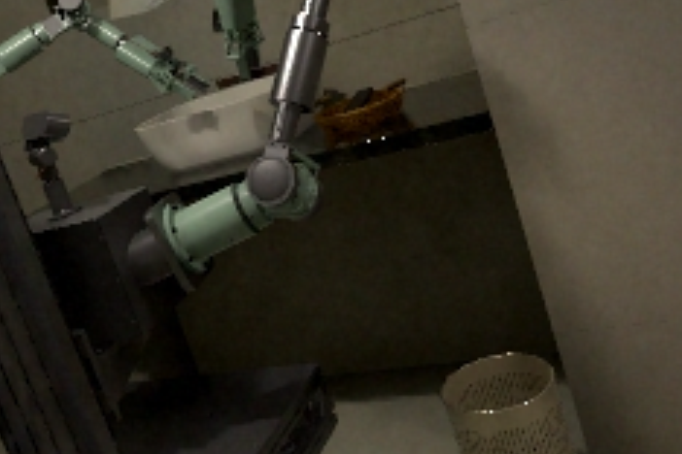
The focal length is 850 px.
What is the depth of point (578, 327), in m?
1.594
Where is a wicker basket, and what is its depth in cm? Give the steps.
Pixel: (359, 117)
Opposite edges: (321, 126), (404, 94)
Size in the image = √((404 - 321)² + (126 - 94)²) = 89 px
True size ≈ 19.0 cm
Depth = focal length × true size / size in the image = 850 × 19.0 / 89 = 181.5 cm
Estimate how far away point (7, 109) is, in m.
2.673
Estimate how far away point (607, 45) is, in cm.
141.5
